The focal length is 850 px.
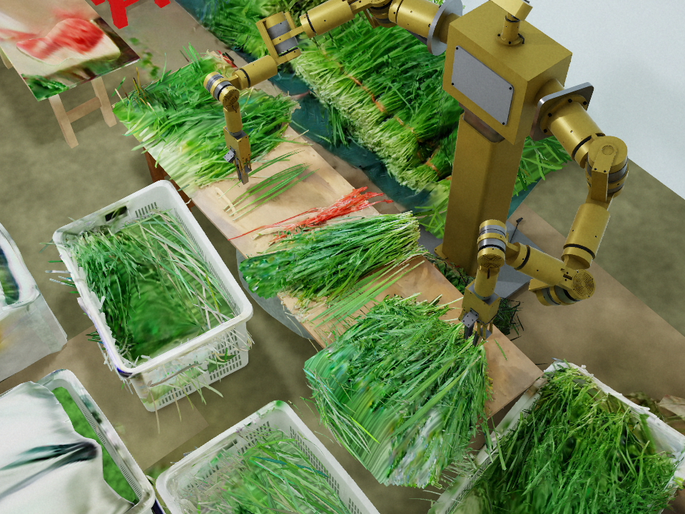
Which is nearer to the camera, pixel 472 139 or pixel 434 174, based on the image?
pixel 472 139

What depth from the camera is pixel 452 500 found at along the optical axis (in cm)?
240.7

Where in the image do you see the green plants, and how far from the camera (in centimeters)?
(295, 489), 246.5 centimeters

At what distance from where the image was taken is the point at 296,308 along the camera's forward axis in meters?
2.61

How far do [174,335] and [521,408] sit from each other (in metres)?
1.13

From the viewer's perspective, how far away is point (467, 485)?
2447 mm

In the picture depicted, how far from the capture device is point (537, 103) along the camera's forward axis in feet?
7.54

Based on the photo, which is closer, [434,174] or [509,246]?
[509,246]

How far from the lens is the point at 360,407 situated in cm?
233.2

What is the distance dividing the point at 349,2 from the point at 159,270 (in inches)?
42.86

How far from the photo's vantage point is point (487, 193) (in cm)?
278.5

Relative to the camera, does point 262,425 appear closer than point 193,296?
Yes

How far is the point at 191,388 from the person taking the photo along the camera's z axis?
2.91 metres

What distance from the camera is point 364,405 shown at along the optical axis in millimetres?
2327

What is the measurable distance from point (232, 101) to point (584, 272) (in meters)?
1.13

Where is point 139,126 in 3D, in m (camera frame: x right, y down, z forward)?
(-0.733, -0.473, 3.052)

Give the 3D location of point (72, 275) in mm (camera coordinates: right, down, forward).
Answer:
(-902, 61, 2814)

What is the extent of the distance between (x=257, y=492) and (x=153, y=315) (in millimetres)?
730
